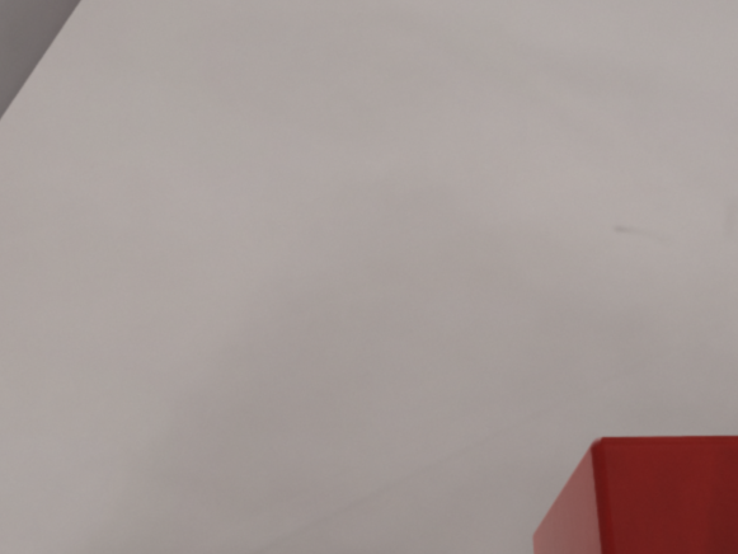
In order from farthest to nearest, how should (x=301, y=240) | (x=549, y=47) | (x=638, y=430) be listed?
(x=549, y=47), (x=301, y=240), (x=638, y=430)

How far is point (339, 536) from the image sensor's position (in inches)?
8.68

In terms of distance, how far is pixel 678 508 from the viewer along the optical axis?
9.1 cm

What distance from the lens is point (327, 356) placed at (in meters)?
0.24

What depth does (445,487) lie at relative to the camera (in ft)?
0.73

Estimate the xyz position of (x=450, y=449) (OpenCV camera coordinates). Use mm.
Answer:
(19, 41, 228)

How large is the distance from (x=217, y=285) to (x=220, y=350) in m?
0.02

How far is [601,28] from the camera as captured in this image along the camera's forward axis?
27.9 centimetres

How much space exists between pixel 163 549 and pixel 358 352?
0.07 meters

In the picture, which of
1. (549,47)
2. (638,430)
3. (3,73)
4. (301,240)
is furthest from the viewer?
(3,73)

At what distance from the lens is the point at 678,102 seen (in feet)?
0.87

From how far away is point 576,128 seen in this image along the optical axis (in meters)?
0.26

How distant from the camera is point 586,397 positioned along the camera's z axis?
9.09 inches

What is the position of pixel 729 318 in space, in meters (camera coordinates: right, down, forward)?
(0.089, 0.010, 0.237)

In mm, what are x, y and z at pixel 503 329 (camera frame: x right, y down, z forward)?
(34, 13, 240)

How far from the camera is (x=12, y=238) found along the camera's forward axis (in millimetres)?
260

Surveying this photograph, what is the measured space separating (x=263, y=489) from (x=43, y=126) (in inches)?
4.93

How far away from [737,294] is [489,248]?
0.06 metres

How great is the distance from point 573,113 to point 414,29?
0.176ft

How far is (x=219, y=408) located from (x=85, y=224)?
0.217ft

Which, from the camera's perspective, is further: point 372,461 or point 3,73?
point 3,73

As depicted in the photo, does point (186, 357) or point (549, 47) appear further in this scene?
point (549, 47)

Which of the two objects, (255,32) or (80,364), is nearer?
(80,364)
